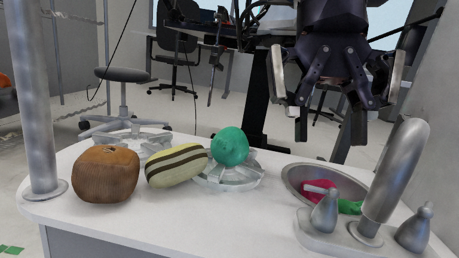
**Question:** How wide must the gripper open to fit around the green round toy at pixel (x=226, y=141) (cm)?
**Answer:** 6.3

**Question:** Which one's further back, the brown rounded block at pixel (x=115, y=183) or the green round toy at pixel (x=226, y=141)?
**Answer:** green round toy

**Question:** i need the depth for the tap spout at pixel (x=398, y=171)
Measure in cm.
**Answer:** 15.1

